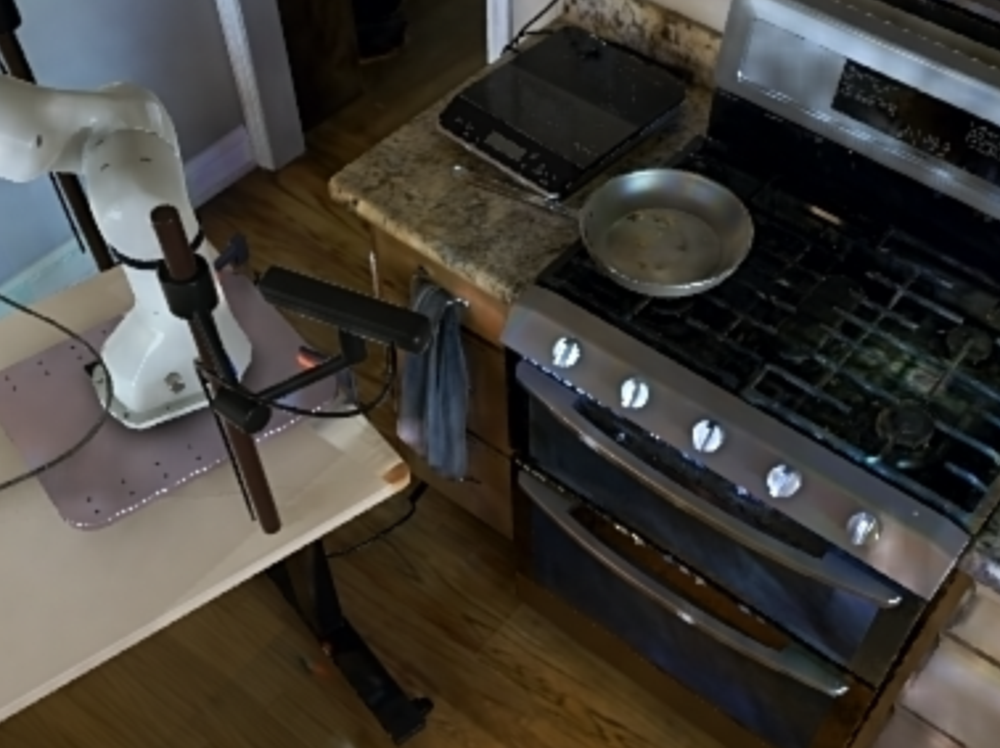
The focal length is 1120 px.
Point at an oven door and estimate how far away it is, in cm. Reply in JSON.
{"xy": [588, 574], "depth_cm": 212.0}
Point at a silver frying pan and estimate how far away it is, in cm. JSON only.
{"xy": [699, 215], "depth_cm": 180.9}
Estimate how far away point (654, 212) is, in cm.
181.2
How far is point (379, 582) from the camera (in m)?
2.498
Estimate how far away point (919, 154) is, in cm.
170.8
